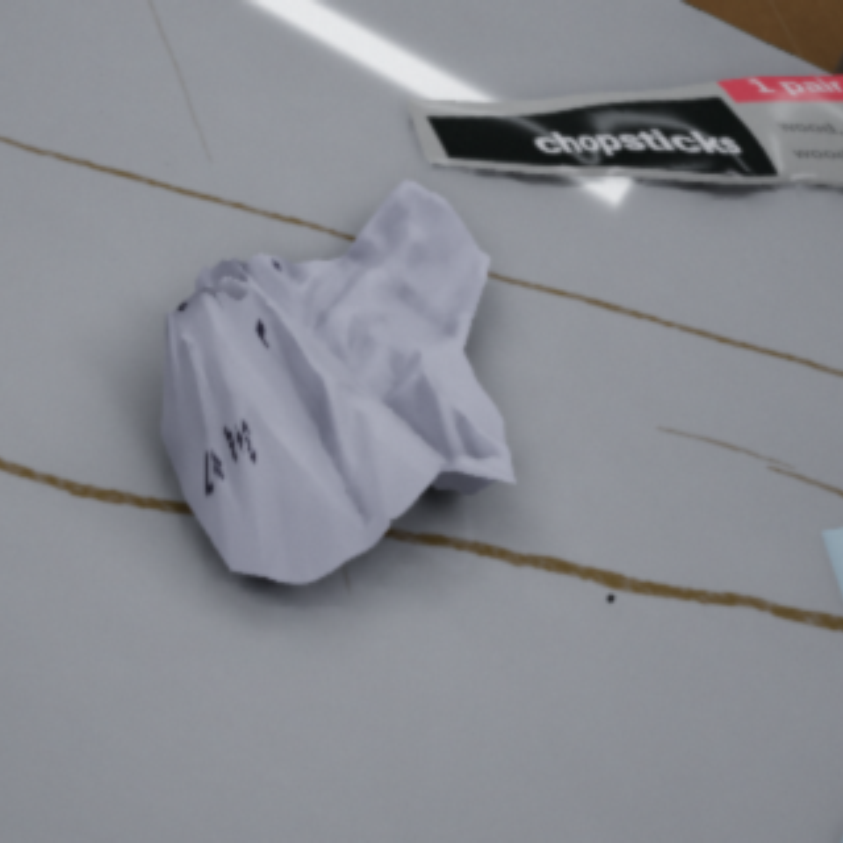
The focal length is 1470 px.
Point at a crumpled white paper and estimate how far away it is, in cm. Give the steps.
Position in the image: (388, 380)
Edge pixels: (171, 461), (468, 332)
Size in the image = sqrt((468 - 171)**2 + (461 - 332)**2) = 324 px
Physical size ~ 10.8 cm
Distance = focal length * physical size / size in the image = 1470 * 10.8 / 324 = 49.0 cm
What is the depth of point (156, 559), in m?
0.466
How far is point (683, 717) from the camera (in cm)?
46.1
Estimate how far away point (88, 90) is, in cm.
54.5
